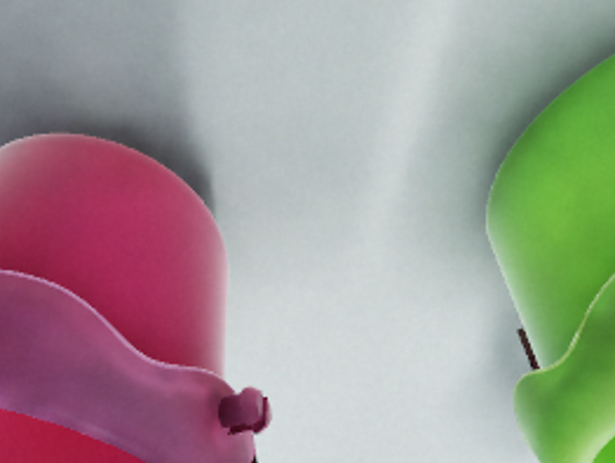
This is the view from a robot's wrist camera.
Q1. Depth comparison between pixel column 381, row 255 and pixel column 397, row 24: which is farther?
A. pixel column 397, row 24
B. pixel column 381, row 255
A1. B.

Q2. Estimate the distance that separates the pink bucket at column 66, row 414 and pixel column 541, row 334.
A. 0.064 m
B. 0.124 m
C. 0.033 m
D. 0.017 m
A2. B.

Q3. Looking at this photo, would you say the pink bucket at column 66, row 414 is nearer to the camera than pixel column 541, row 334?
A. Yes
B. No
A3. A.

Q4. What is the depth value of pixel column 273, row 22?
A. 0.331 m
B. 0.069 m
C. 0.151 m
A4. C.

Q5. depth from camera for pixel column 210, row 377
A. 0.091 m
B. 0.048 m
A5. A.

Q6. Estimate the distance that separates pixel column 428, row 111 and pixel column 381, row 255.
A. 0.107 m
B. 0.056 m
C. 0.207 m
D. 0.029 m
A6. B.

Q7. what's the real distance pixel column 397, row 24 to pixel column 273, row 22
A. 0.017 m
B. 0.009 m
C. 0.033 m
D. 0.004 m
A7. C.

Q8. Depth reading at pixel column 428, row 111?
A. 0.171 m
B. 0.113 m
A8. A.

